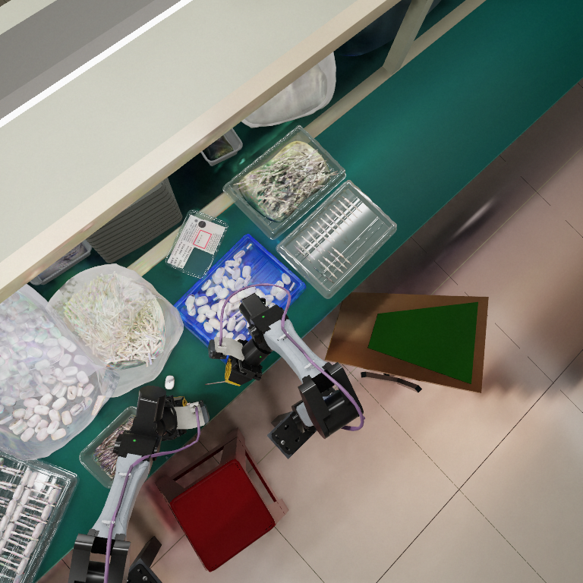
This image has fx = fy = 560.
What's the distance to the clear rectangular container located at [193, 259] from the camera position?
1.52 meters
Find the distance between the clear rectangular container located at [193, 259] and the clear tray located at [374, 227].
0.52 meters
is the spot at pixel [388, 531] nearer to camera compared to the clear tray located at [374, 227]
no
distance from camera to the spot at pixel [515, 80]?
1.80 meters
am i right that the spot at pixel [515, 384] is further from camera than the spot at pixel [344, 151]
yes
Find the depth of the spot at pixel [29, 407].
1.37 meters
